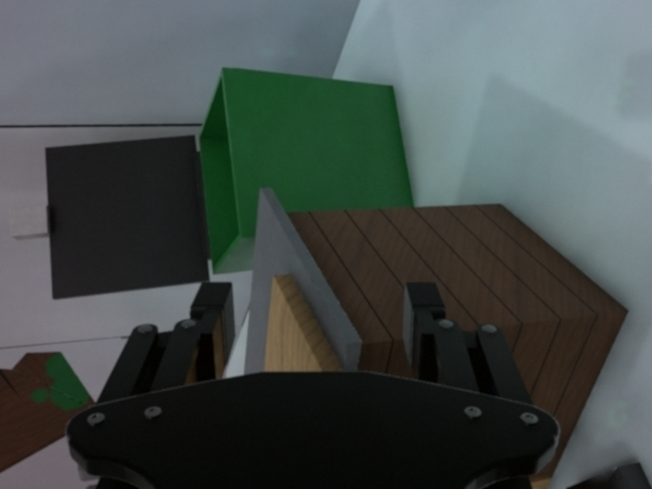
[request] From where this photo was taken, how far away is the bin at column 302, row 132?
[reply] 380 millimeters
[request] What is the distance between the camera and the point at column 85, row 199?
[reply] 447 millimeters
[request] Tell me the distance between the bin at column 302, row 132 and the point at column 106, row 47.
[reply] 163 millimeters
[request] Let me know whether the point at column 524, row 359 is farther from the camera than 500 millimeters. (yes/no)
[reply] No
